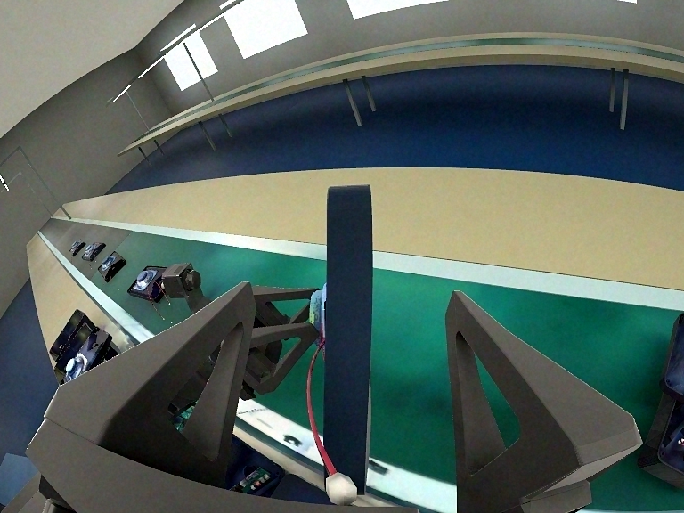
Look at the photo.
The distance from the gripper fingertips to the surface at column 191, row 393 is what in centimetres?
28.4
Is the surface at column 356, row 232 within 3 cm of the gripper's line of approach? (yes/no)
yes
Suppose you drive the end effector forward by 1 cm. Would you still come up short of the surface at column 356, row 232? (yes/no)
yes
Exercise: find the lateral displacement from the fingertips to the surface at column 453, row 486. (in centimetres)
right 16.3
